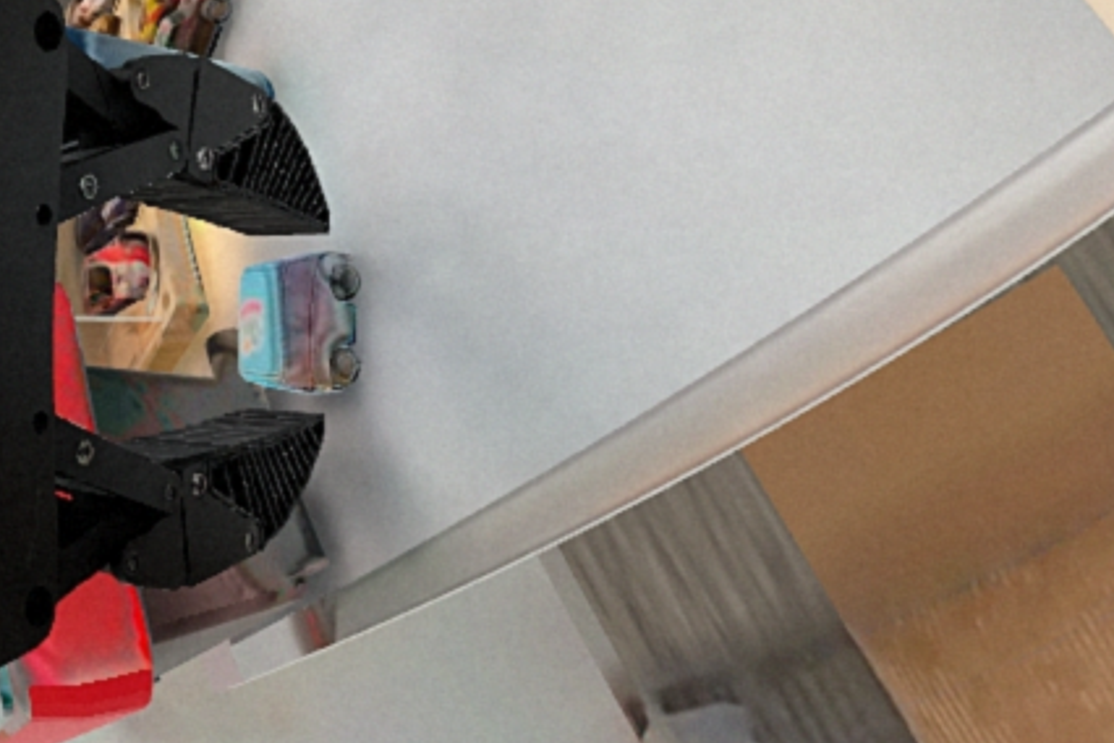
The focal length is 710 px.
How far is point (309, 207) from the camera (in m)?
0.173
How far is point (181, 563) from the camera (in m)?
0.116
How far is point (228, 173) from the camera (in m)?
0.132
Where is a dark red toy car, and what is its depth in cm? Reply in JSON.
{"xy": [176, 32], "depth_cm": 24.8}
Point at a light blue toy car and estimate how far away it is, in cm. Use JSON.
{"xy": [275, 312], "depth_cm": 18.4}
